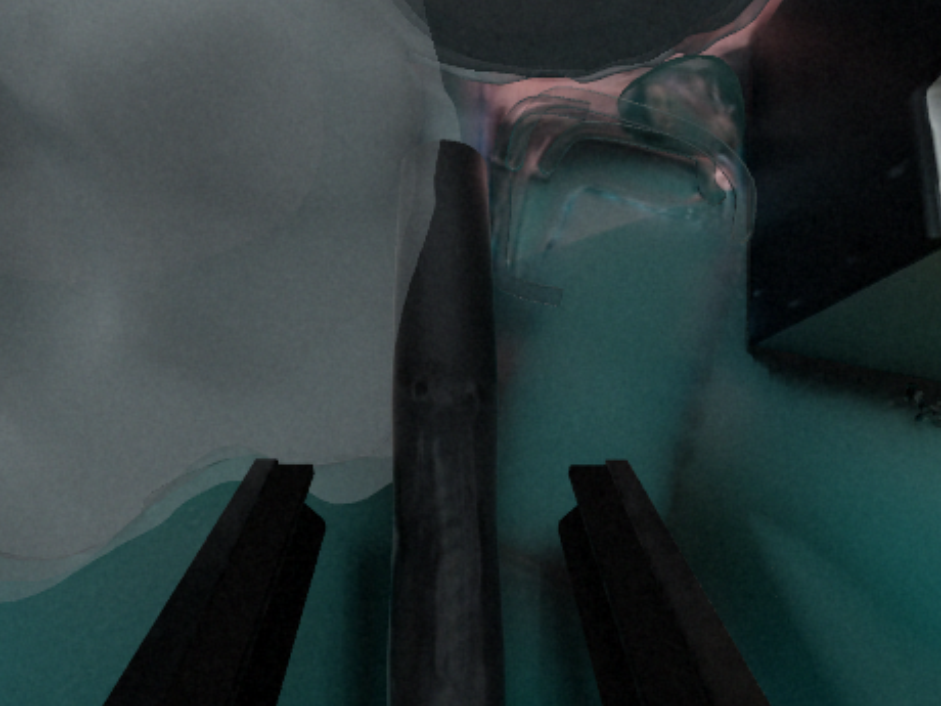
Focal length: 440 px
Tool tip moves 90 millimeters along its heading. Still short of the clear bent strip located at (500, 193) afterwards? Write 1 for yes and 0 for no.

1

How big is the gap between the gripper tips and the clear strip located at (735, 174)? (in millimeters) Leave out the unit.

199

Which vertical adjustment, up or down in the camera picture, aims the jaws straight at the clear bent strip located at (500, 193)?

up

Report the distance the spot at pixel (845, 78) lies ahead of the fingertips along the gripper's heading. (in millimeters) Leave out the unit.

120

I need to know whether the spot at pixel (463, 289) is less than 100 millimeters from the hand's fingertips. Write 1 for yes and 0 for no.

1

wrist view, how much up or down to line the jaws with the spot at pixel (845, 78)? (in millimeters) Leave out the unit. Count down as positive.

-80

